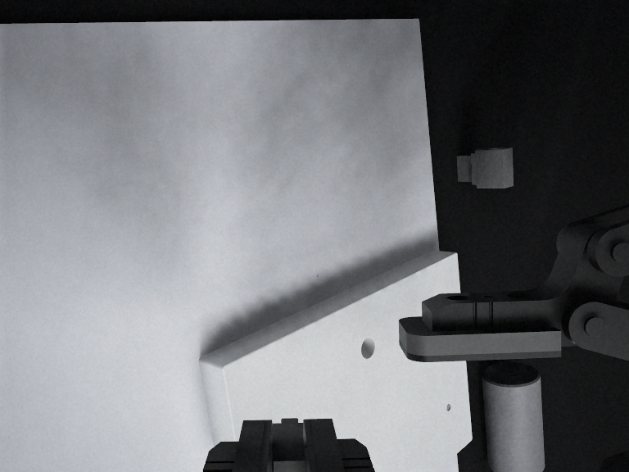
The gripper is lined up with the grey block once it moves 0.11 m to the right and 0.07 m up.
In the pointing direction, the distance still to close between the jaws and the thick grey cylinder is 0.21 m.
Relative to my fingers, the thick grey cylinder is on my right.
The gripper's remaining advance to be level with the grey block is 0.19 m.
